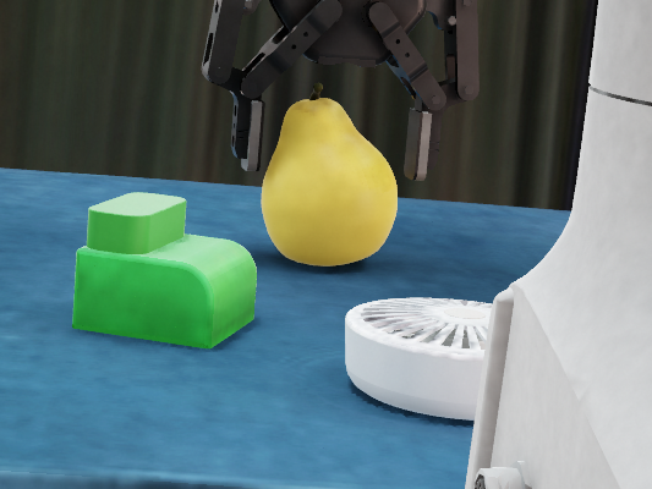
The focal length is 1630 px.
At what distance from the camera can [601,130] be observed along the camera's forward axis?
1.348 ft

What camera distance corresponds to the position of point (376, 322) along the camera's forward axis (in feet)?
2.086

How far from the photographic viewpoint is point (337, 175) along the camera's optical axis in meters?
0.851

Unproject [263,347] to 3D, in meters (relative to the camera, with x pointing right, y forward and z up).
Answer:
(-0.027, 0.698, -0.044)

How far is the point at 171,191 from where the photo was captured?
1073 millimetres

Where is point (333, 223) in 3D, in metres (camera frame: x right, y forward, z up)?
(0.004, 0.852, 0.011)

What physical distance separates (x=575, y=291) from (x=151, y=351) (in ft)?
0.996

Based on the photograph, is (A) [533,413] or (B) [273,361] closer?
(A) [533,413]

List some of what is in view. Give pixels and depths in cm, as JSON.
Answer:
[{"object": "green block", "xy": [185, 276], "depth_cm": 68.3}, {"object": "yellow pear", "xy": [341, 180], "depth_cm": 85.1}]

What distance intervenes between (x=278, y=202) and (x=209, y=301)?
185mm

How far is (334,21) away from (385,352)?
0.284 m

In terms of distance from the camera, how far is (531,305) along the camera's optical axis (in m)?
0.420

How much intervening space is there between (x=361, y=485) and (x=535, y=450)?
134 mm

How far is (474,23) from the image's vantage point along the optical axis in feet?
2.875

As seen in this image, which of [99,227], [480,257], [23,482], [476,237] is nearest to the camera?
[23,482]

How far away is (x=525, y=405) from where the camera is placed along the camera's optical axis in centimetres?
42.1

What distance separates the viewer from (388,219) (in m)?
0.869

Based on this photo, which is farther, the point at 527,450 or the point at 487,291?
the point at 487,291
